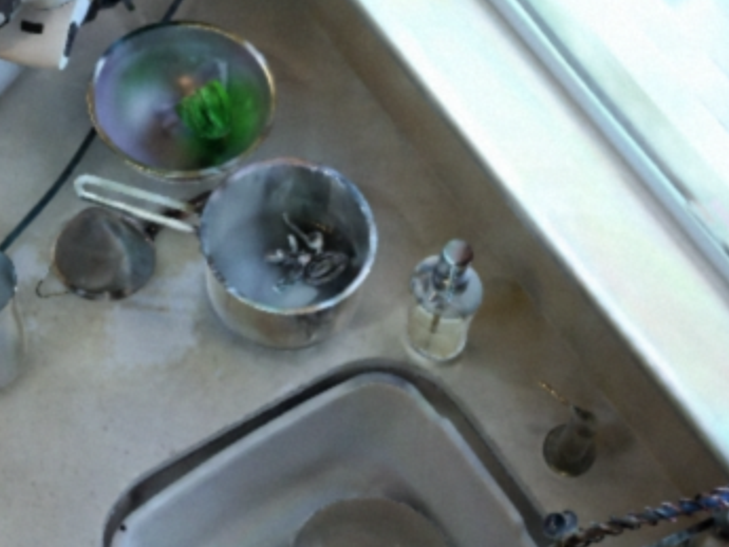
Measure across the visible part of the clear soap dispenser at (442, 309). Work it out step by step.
Actual size ≈ 6.2 cm
Endpoints: (408, 298), (470, 319)
Size in pixels = √((470 − 408)² + (319 − 298)²) = 65 px
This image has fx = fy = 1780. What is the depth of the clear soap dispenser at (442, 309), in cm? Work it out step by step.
Distance = focal length × actual size ÷ size in pixels = 1780 × 6.2 ÷ 65 = 169.8 cm
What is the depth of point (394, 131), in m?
1.934
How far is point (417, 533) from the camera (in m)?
1.865
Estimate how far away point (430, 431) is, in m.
1.788
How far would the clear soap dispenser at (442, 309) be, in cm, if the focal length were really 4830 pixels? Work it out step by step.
Distance = focal length × actual size ÷ size in pixels = 4830 × 6.2 ÷ 65 = 460.7 cm
